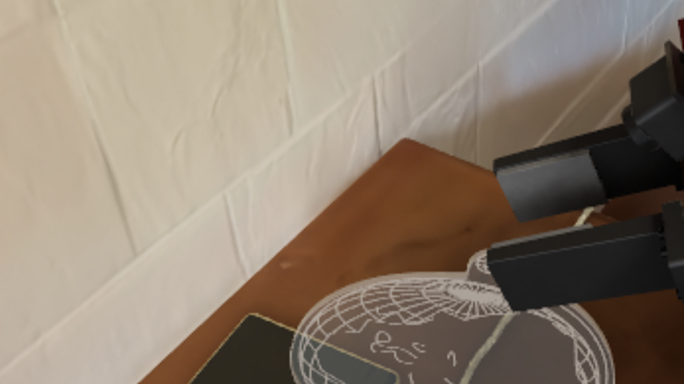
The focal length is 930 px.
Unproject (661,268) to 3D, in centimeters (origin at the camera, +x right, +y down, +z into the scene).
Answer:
(10.6, 2.6, 30.5)

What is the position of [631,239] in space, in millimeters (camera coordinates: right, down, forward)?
(94, 15, 298)

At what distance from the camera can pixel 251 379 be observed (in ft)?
1.944

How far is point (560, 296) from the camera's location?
32.5 centimetres

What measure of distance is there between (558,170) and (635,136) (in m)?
0.051

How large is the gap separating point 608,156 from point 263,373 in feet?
1.056

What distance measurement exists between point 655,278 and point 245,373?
0.344 metres

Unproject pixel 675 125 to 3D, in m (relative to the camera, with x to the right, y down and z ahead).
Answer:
(0.103, -0.021, 0.285)

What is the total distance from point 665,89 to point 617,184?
72 mm

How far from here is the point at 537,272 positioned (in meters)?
0.319

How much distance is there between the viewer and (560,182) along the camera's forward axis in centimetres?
34.8

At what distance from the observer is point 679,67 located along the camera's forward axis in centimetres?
28.6

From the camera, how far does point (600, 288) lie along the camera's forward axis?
318 mm

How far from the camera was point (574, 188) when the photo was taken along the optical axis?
34.9cm

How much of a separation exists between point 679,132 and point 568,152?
2.32 inches

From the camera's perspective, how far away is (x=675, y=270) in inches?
10.95

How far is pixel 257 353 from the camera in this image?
23.90 inches
